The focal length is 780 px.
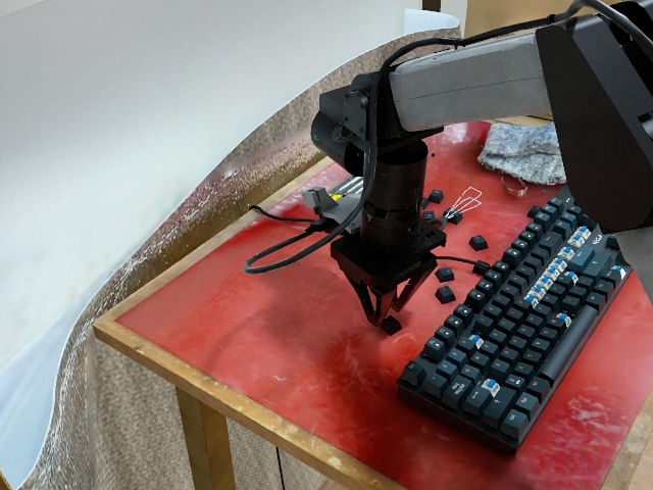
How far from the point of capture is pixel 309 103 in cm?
107.7

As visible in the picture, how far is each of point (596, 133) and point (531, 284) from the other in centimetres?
42.8

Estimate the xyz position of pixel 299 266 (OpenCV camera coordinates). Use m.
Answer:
(-0.032, 0.026, 0.913)

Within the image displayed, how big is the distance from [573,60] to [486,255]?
0.51m

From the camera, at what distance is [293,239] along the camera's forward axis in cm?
78.4

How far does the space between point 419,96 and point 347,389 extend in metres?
0.31

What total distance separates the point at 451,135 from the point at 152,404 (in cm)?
57.4

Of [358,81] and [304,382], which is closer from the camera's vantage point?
[358,81]

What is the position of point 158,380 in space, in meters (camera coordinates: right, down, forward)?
(-0.218, 0.176, 1.008)

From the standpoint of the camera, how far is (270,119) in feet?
3.35

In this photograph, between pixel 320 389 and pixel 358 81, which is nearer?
pixel 358 81

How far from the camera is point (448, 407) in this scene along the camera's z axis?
2.336 ft

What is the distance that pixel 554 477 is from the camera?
677 millimetres

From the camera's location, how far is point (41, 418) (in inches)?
34.06

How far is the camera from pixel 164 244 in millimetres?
932

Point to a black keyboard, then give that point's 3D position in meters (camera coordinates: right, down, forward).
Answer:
(531, 282), at (0.221, 0.040, 0.839)

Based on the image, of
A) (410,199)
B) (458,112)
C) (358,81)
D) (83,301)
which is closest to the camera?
(458,112)

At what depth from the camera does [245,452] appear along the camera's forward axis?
1304mm
